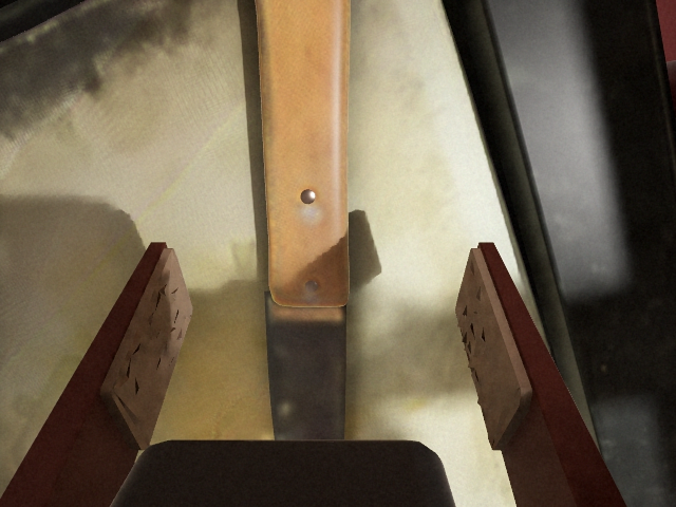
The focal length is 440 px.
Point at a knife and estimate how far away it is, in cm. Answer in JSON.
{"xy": [310, 94], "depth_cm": 12.5}
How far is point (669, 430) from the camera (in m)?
0.157
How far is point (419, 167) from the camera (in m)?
0.144
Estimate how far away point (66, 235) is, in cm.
15.0
